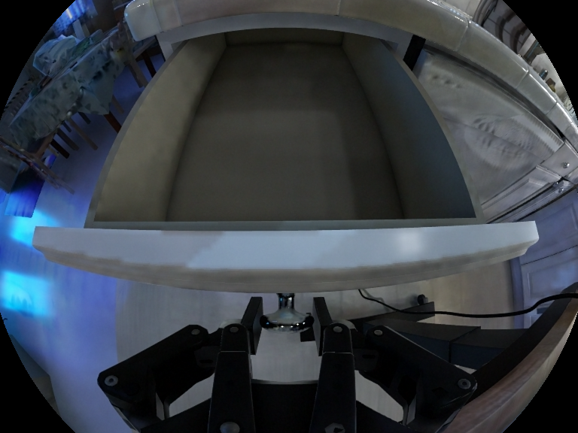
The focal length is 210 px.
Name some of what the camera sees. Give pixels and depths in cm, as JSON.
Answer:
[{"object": "panel", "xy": [501, 219], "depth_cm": 72.4}, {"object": "drawer", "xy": [339, 203], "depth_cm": 20.4}]

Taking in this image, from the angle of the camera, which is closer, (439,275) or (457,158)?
(439,275)

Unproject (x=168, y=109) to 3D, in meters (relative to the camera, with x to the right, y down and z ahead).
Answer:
(-0.131, -0.116, 0.181)

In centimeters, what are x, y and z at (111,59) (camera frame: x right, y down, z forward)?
(-109.6, -97.5, 69.2)

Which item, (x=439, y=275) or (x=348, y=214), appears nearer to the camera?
(x=439, y=275)

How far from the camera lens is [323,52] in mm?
326

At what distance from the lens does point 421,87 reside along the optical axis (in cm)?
15.0

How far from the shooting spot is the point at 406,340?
70 millimetres

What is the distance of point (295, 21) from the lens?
0.167m

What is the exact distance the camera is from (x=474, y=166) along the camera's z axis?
0.361m

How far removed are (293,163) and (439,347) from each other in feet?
1.476

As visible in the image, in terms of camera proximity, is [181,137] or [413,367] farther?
[181,137]

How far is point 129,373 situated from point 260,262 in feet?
0.219

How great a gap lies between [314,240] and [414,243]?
0.036 metres

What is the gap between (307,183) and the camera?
212 millimetres

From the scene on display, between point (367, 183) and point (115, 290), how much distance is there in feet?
4.156

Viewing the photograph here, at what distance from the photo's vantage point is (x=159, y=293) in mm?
831

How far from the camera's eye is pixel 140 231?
0.064m
